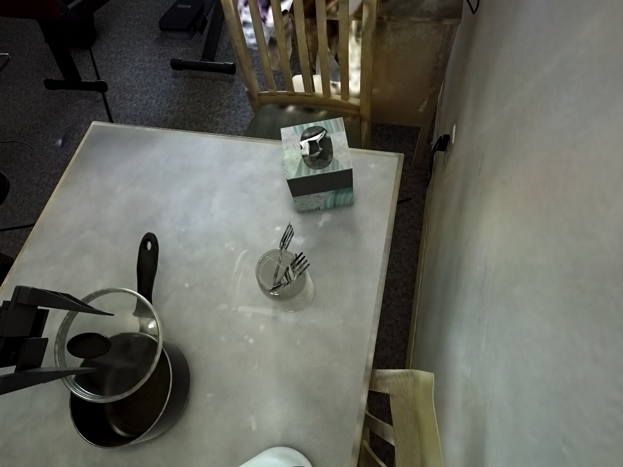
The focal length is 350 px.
What is the depth value of the point at x=21, y=229?
=> 1.712 meters
Can you tell how far the silver fork located at x=281, y=255 is from the camera?
=> 0.530 meters
Which is closer to the camera if you compare the point at x=412, y=386 and the wooden chair located at x=269, y=105?
=> the point at x=412, y=386
camera to the point at x=198, y=268 distance pls
=> 0.687 meters
Of the point at x=126, y=254 and the point at x=388, y=133, which sits deeper in the scene?
=> the point at x=388, y=133
Measured from the camera, is the point at x=440, y=11 farther than the point at x=297, y=424?
=> yes
Tell me how far it is between the silver fork located at x=281, y=255 and the wooden chair located at x=269, y=105.
=> 0.844 meters
Report the point-to-point distance between the point at x=388, y=133 and the point at x=412, y=386.
=> 1.416 meters
